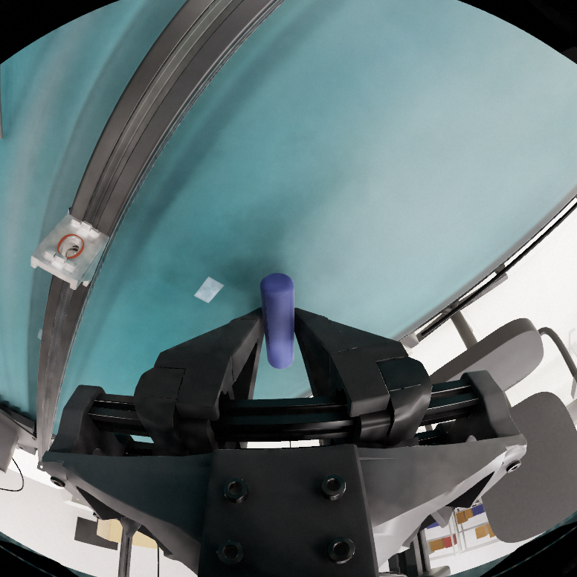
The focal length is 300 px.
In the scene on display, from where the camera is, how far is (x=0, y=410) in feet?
0.790

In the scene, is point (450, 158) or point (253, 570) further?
point (450, 158)

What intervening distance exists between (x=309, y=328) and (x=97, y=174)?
0.100m

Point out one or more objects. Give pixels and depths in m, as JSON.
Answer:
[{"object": "purple-blue cylinder", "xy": [284, 303], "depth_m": 0.135}, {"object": "metal bracket", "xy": [59, 264], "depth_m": 0.073}]

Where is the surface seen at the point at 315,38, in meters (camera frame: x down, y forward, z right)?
(-0.098, 0.087, 0.012)

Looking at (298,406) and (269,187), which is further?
(269,187)

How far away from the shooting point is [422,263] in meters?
0.165

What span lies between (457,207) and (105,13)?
0.192m

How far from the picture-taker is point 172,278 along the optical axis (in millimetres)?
159

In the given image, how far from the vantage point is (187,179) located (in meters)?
0.123

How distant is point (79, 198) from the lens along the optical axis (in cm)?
8.4

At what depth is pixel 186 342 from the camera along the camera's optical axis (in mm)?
102

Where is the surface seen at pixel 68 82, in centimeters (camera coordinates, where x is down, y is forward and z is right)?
(-9.2, 8.1, -9.4)

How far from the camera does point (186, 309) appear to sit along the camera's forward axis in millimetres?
175

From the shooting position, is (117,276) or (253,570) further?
(117,276)

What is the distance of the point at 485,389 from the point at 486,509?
129.9 cm

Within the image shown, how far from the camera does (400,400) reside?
0.242 ft

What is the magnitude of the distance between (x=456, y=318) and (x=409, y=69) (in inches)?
46.84
